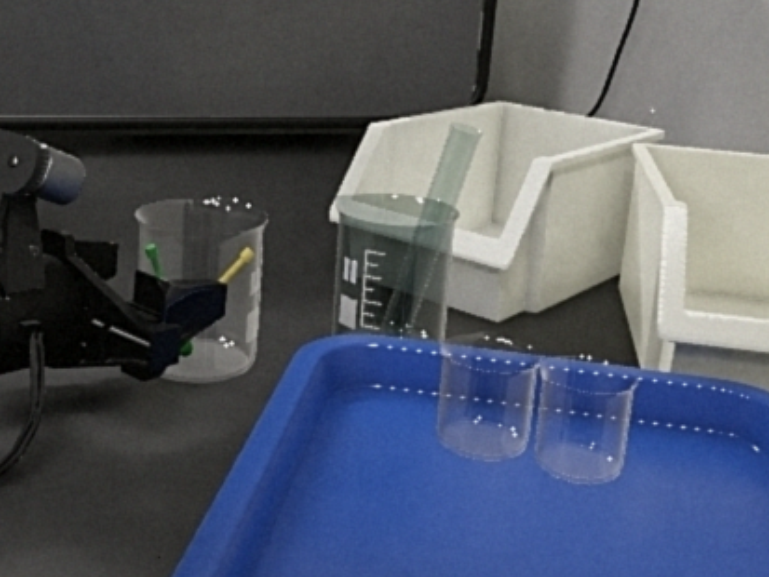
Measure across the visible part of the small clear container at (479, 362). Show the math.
Real size ≈ 4.8 cm
Edge pixels: (439, 388), (532, 403)
Size in pixels = √((532 - 439)² + (403 - 388)²) = 94 px
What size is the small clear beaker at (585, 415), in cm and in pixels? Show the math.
Real size ≈ 6.8 cm
Edge pixels: (581, 483), (590, 355)
Size in pixels = √((590 - 581)² + (483 - 355)²) = 128 px
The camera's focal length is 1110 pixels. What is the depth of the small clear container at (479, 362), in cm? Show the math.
Depth = focal length · real size / size in pixels = 1110 · 4.8 / 94 = 56.7 cm
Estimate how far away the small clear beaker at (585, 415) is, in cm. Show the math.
Depth = focal length · real size / size in pixels = 1110 · 6.8 / 128 = 59.0 cm
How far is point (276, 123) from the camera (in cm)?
123.8
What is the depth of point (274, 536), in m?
0.494
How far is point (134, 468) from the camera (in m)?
0.552
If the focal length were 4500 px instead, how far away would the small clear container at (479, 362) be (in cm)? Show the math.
Depth = focal length · real size / size in pixels = 4500 · 4.8 / 94 = 229.8 cm
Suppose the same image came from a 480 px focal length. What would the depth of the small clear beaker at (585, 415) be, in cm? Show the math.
Depth = focal length · real size / size in pixels = 480 · 6.8 / 128 = 25.5 cm
